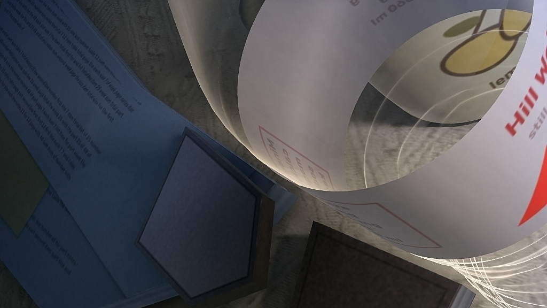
### Of the two, the surface at [79, 307] and the surface at [249, 274], which is closest to the camera?
A) the surface at [249, 274]
B) the surface at [79, 307]
A) the surface at [249, 274]

### If I'm looking through this camera, how far away is the surface at [527, 118]?
A) 0.19 meters
B) 0.06 meters
C) 0.09 meters
D) 0.13 meters
D) 0.13 meters

### please estimate depth for the surface at [156, 283]
A) 0.19 meters
B) 0.35 meters
B) 0.35 meters

### Say the depth of the surface at [64, 221].
A) 0.42 meters
B) 0.27 meters
A) 0.42 meters

### How far does the camera sit from the surface at [227, 252]?
A) 0.32 meters
B) 0.66 meters
A) 0.32 meters

